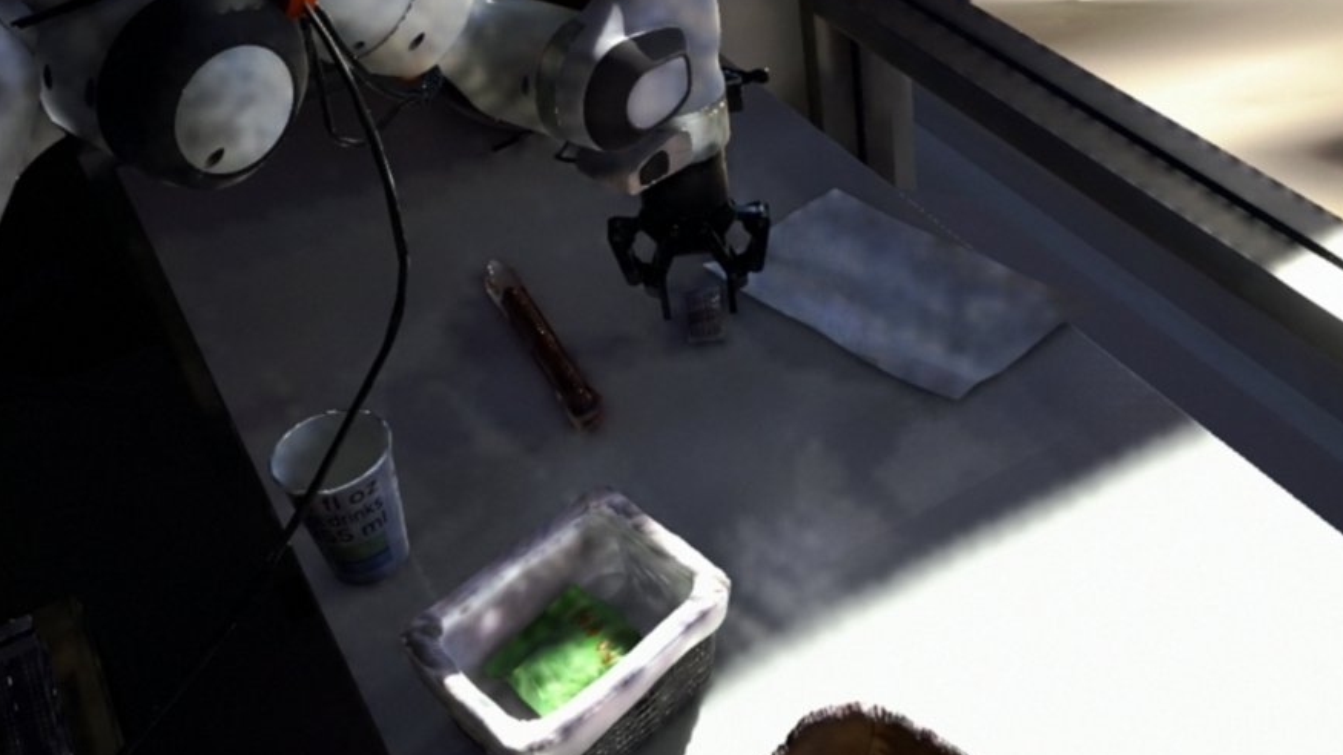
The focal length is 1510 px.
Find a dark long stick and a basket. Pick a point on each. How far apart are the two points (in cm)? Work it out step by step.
Dark long stick: at (570, 389), depth ≈ 127.6 cm
Basket: at (656, 579), depth ≈ 106.4 cm
Gap across the image ≈ 14.8 cm
Depth gap = 127.6 − 106.4 = 21.2 cm
Total distance = √(gap across the image² + depth gap²) = √(14.8² + 21.2²) = 25.9 cm
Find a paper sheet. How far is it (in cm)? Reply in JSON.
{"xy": [984, 309], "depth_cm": 132.1}
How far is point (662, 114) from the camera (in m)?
1.120
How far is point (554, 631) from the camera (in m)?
1.044
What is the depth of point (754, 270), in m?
1.312
